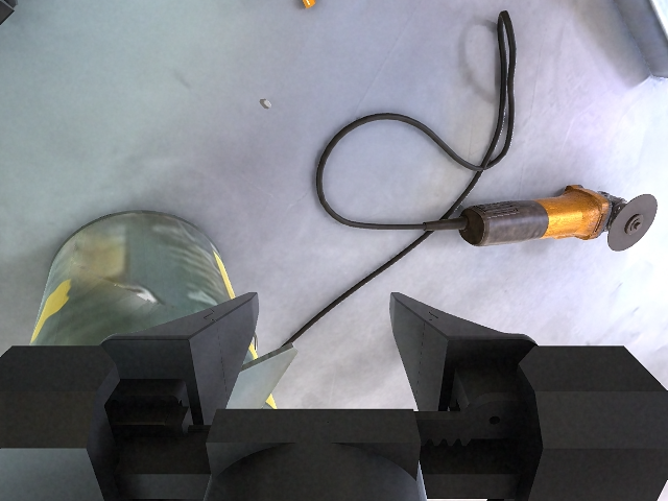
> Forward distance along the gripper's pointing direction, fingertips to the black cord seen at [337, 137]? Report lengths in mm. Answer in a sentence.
The along-axis distance from the fingertips to the black cord seen at [337, 137] works out to 274 millimeters.
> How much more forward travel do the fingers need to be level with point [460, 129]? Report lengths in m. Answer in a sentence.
Depth-wise, along the approach, point [460, 129] lies in front of the fingers by 0.343 meters.
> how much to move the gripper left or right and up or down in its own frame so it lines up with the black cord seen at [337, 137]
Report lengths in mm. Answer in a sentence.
In the gripper frame, pointing the fingers straight at the black cord seen at [337, 137] calls for a shift of 8 millimeters to the right and 25 millimeters up.
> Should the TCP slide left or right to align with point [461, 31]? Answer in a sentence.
Relative to my fingers, point [461, 31] is on my right.
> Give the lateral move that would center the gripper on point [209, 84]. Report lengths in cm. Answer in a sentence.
The sideways correction needed to align the end effector with point [209, 84] is 10.5 centimeters to the left.
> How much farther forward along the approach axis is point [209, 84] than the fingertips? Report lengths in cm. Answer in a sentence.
Ignoring sideways offset, point [209, 84] is ahead of the fingertips along the approach axis by 22.9 centimeters.
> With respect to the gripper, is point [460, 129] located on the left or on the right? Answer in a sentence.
From the hand's current position, point [460, 129] is to the right.
